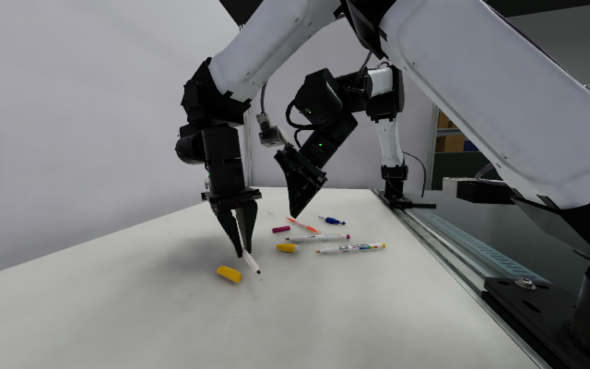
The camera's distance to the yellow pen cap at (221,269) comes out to 27.2 centimetres.
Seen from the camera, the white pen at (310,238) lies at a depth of 38.0 centimetres.
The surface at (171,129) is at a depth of 63.8 centimetres.
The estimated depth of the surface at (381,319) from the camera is 19.6 centimetres.
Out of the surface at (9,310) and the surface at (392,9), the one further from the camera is the surface at (9,310).
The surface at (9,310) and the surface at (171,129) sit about 55.2 centimetres from each other.
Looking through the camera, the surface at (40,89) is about 35.4 centimetres away.
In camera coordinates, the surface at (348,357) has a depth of 16.0 centimetres.
